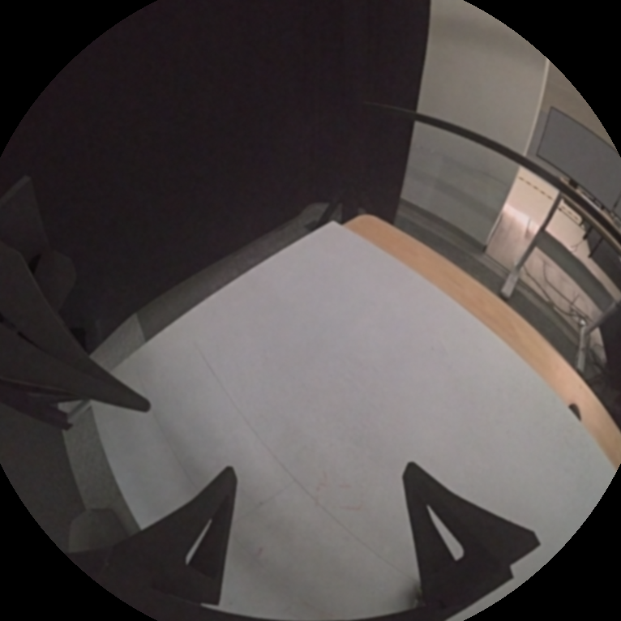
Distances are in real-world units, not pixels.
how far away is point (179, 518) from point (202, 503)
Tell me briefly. distance from point (202, 503) to point (179, 518) is roughly 13 millimetres
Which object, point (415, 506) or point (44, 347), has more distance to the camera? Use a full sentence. Of point (415, 506) and point (44, 347), the one sitting further away is point (415, 506).
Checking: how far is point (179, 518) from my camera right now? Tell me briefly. Point (179, 518) is at a depth of 53 millimetres.
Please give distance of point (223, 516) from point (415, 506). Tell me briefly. The Euclidean distance from point (223, 516) to point (415, 506) measures 92 millimetres.
